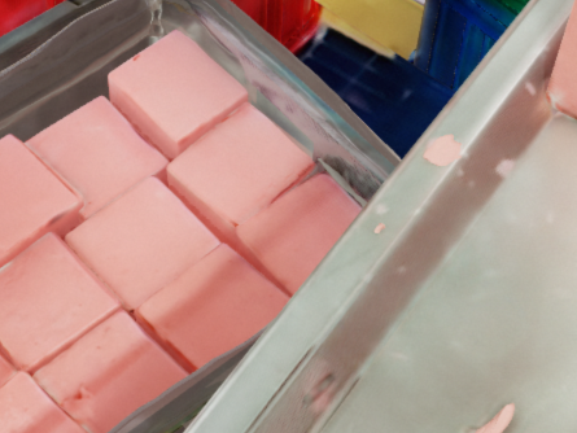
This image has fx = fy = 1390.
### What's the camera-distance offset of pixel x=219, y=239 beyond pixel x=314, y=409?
About 0.385 m.

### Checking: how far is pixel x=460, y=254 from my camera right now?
It's about 0.784 m away.

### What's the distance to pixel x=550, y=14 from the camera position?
Its depth is about 0.860 m.

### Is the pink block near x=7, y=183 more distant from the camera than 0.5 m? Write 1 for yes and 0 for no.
1

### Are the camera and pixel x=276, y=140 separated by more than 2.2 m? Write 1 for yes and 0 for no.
0

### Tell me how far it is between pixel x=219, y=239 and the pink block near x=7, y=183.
0.173 m or so.

